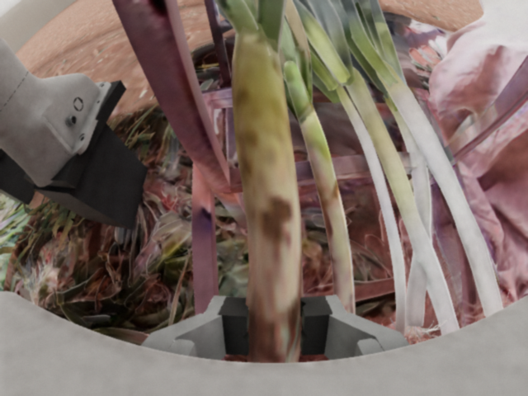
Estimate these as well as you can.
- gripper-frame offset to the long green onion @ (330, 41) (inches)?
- 2.9 in to the right; 9.4 in up; 6.6 in forward
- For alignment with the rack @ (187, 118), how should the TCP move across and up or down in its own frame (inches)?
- 2.0 in to the left; 3.6 in up
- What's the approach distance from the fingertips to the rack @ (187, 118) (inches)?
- 1.6 in
